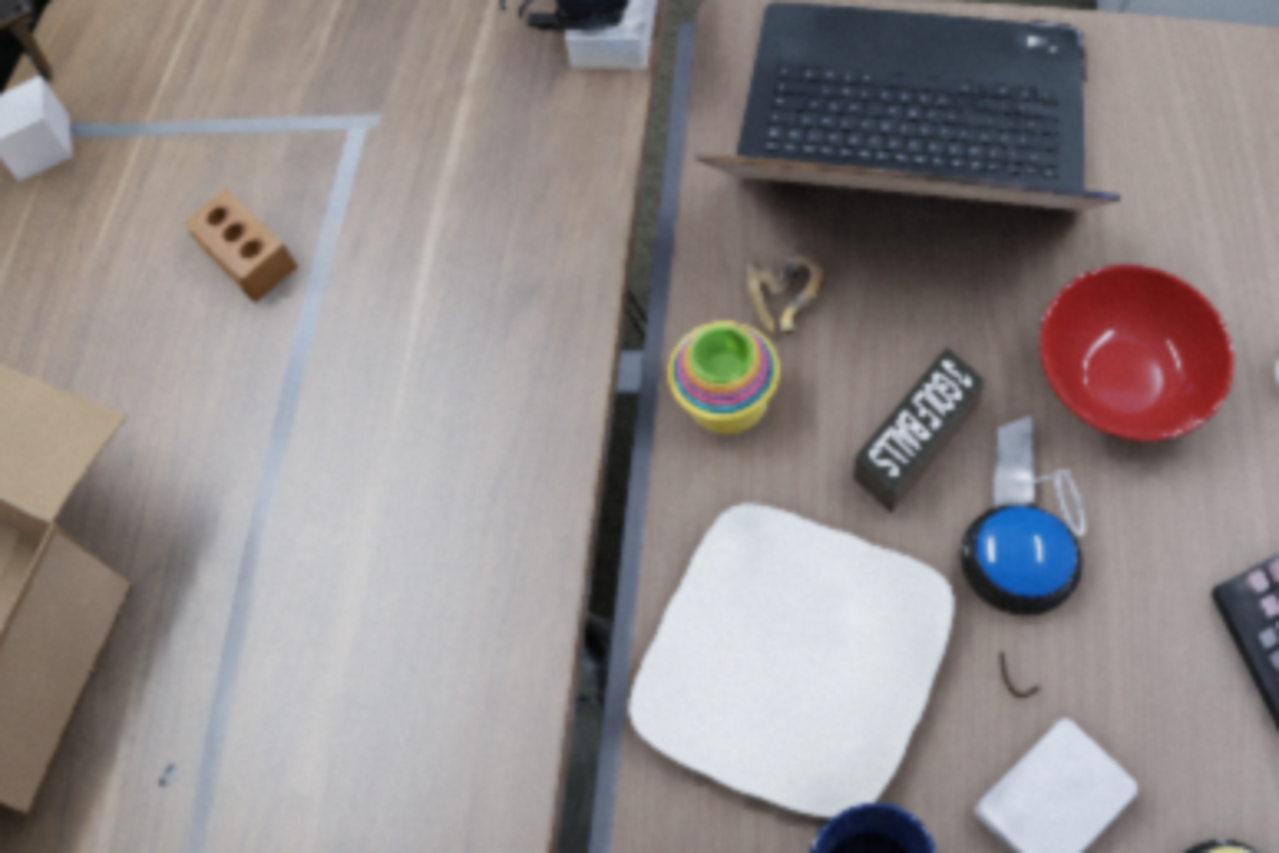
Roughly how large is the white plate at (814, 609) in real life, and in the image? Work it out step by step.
Actual size ~ 20.2 cm
Edges: (671, 603), (918, 717)
Size in pixels = sqrt((918 - 671)**2 + (717 - 603)**2) = 272 px
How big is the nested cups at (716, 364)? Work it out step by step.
Actual size ~ 8.2 cm
Edges: (687, 335), (763, 411)
Size in pixels = sqrt((763 - 687)**2 + (411 - 335)**2) = 107 px
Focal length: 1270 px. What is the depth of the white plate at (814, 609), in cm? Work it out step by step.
Distance = focal length * actual size / size in pixels = 1270 * 20.2 / 272 = 94.3 cm
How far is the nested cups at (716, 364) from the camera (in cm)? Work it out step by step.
Distance = focal length * actual size / size in pixels = 1270 * 8.2 / 107 = 97.3 cm
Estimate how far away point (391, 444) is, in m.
0.989
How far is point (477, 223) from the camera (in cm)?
108.9
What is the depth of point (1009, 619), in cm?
90.6
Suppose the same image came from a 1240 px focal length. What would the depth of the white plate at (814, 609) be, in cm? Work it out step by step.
Distance = focal length * actual size / size in pixels = 1240 * 20.2 / 272 = 92.1 cm
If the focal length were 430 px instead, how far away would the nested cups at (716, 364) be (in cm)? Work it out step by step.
Distance = focal length * actual size / size in pixels = 430 * 8.2 / 107 = 33.0 cm
